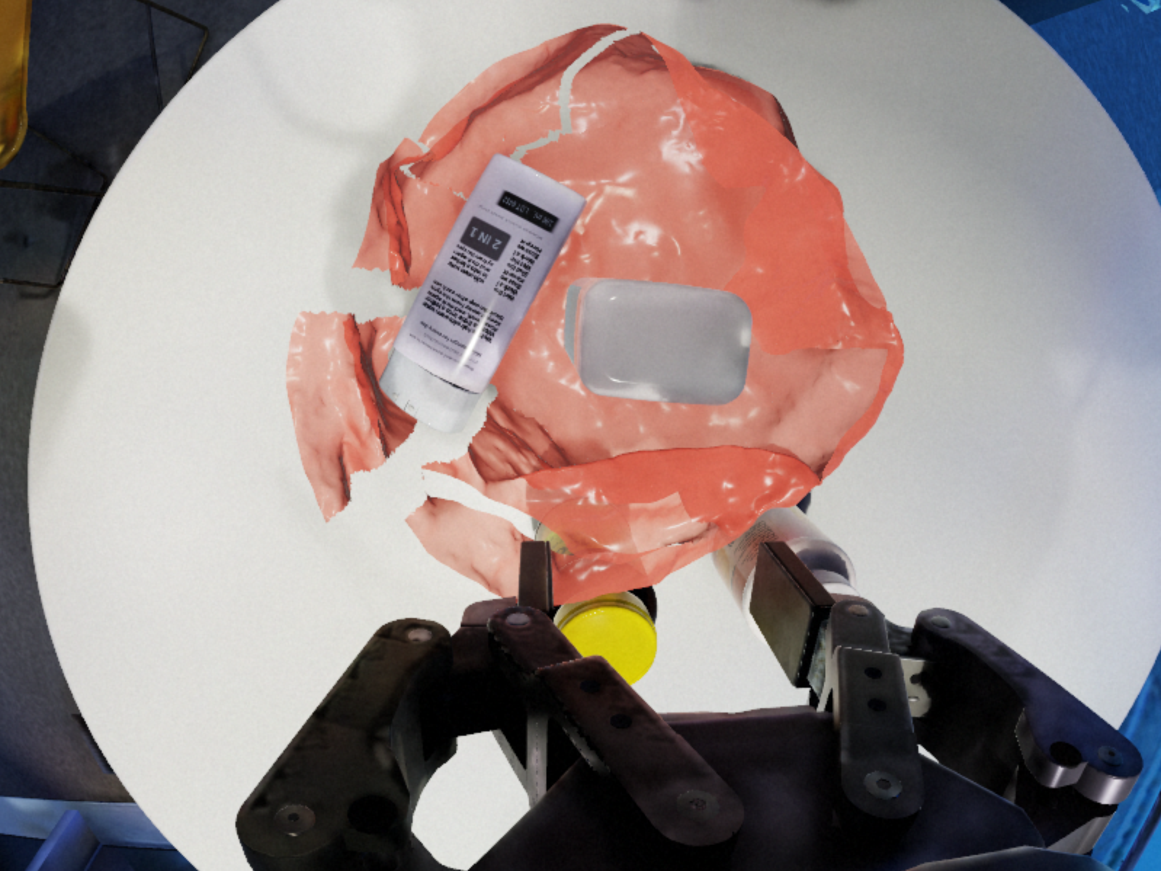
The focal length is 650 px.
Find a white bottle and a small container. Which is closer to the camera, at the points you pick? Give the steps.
White bottle: at (532, 207), depth ≈ 24.3 cm
Small container: at (644, 320), depth ≈ 20.2 cm
Comparison: 20.2 < 24.3
Closer: small container
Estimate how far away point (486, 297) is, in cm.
25.9
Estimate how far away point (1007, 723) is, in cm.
9.0
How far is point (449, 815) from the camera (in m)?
0.412
